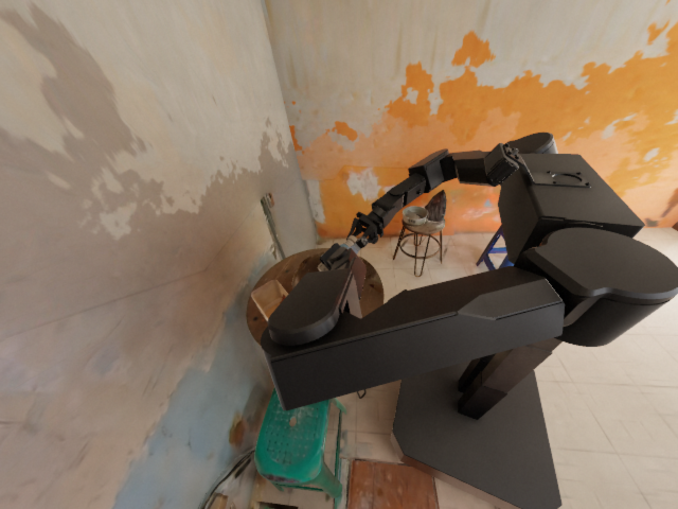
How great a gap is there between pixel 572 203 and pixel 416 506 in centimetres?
136.2

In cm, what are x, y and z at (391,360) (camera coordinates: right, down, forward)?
(5.5, 11.0, 23.9)

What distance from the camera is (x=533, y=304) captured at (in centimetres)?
25.1

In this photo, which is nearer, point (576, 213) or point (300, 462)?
point (576, 213)

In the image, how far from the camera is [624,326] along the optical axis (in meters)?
0.258

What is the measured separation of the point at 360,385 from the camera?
24.1 cm

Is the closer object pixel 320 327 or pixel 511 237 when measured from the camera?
pixel 320 327

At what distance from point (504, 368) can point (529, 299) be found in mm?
612

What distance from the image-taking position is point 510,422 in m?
0.997

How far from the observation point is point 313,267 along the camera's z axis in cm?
95.6

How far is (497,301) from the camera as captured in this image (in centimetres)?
25.4

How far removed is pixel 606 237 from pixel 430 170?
1.969ft

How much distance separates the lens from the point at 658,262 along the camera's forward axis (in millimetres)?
253

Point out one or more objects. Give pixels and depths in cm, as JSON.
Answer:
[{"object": "dark pointed bag", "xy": [435, 214], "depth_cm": 177.8}, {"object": "green plastic stool", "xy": [302, 442], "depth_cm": 84.2}, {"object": "blue stool", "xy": [486, 259], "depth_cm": 184.5}]

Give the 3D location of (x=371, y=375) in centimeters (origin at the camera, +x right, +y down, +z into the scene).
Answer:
(3.4, 12.8, 24.0)

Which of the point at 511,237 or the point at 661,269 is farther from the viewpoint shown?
the point at 511,237

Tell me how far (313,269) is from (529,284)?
2.525ft

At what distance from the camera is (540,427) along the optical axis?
973 mm
